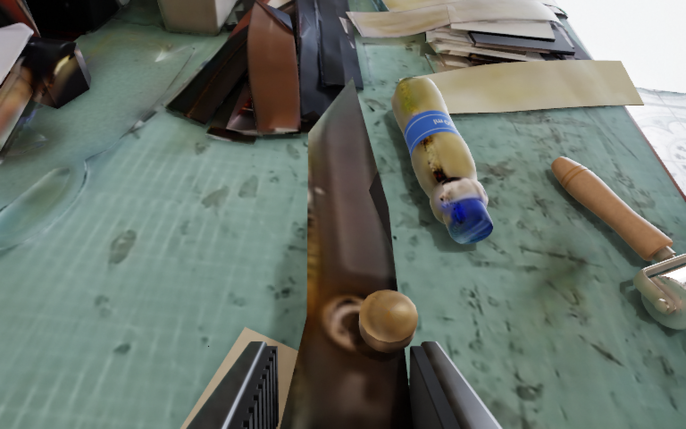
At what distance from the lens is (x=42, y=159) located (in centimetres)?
33.6

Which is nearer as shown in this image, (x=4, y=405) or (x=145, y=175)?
(x=4, y=405)

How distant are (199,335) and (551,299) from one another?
0.23 m

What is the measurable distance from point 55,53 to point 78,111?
53mm

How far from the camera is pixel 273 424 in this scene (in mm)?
99

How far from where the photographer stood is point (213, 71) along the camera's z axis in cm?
41.7

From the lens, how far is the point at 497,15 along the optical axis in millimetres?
529

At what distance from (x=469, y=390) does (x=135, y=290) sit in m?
0.24

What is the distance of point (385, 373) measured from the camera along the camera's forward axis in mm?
108

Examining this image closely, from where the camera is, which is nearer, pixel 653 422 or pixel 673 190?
pixel 653 422

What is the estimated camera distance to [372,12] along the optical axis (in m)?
0.56

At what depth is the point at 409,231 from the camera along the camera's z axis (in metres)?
0.32

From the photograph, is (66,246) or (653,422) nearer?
(653,422)

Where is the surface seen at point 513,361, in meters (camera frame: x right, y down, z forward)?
(0.105, 0.091, 0.253)

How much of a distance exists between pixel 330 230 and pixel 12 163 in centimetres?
32.8

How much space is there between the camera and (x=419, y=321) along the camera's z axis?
26.6cm

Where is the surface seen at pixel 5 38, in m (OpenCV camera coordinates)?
(-0.289, -0.151, 0.352)

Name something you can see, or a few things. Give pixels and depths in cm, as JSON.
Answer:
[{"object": "cream leather strip", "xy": [553, 83], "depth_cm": 45.8}, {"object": "hand roller", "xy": [658, 304], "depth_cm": 26.6}, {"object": "brown leather strip", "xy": [272, 46], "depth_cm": 44.2}, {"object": "plastic bottle", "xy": [443, 181], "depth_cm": 29.6}]
